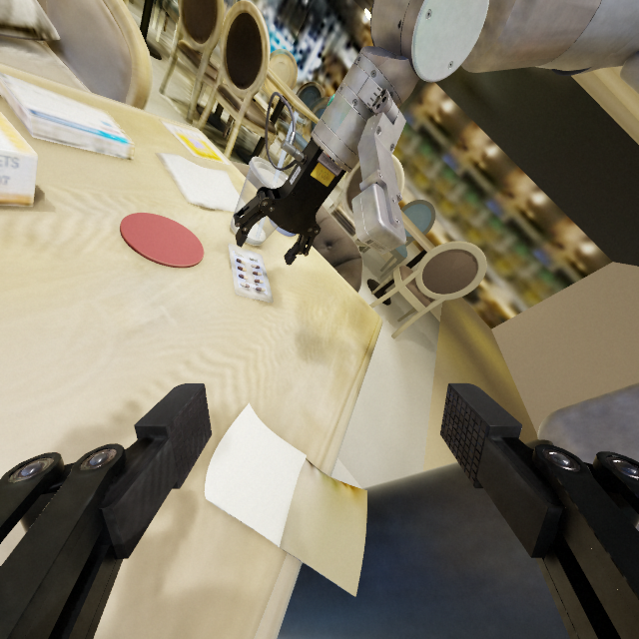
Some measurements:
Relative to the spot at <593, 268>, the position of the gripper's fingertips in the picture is lower.
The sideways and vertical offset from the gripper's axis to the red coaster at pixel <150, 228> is 21 cm to the left and 7 cm up.
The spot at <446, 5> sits 28 cm from the gripper's fingertips.
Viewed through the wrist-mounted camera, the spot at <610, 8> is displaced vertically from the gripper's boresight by 26 cm up.
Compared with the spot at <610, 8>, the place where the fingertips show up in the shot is lower.
